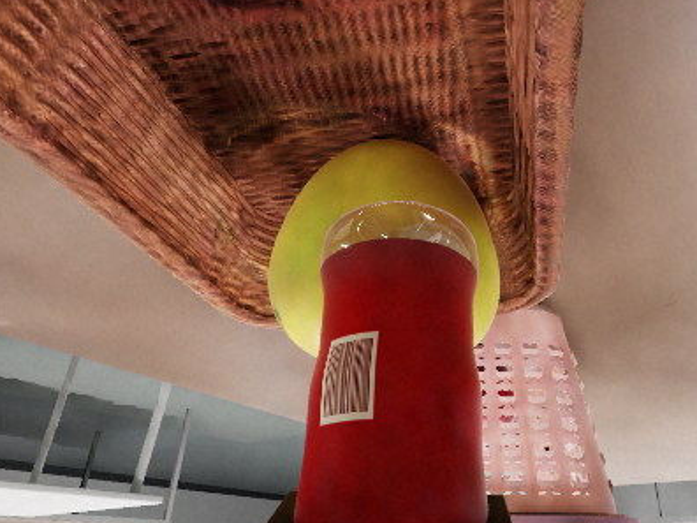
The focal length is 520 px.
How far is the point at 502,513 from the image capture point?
12.6 centimetres

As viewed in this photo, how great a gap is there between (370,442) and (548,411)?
270 mm

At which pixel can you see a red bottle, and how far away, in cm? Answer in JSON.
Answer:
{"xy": [412, 284], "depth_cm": 14.4}

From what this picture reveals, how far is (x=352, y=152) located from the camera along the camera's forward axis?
245 millimetres

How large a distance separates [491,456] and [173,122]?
27.0 centimetres

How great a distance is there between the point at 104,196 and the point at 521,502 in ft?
0.933

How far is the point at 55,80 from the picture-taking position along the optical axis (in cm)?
21.5

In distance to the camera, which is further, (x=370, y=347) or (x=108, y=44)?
(x=108, y=44)

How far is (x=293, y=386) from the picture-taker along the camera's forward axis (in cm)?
65.2

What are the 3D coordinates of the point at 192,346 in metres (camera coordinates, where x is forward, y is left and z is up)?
(0.554, 0.148, -0.091)

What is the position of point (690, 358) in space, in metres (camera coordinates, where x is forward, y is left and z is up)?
(0.486, -0.366, -0.104)

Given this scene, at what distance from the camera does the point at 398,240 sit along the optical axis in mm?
149

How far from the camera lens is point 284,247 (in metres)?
0.225

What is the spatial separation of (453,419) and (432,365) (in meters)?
0.015

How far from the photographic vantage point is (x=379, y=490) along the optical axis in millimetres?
115

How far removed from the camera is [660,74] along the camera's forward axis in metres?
0.220
